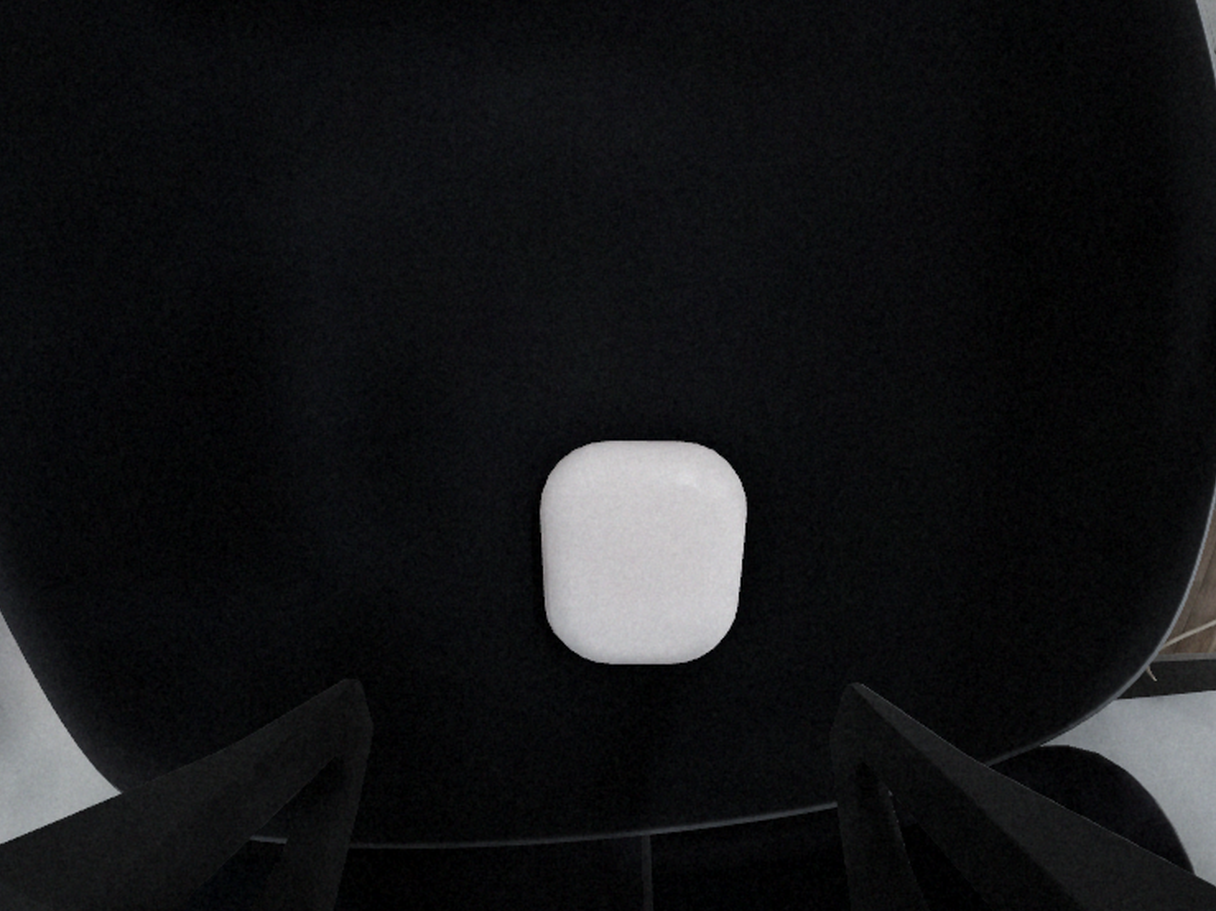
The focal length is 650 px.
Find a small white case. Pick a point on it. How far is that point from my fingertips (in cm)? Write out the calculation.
Where the fingertips would meet: at (600, 713), depth ≈ 11.4 cm
Small white case: at (632, 592), depth ≈ 16.0 cm
Ahead = object depth − fingertip depth = 16.0 − 11.4 = 4.6 cm
Right of the fingertips ≈ 1.0 cm
Down from the fingertips ≈ -1.8 cm
Distance = √(ahead² + right² + down²) = √(4.6² + 1.0² + (-1.8)²) = 5.0 cm
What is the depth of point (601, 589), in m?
0.160
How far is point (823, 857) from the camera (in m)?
0.262
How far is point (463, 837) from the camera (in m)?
0.237
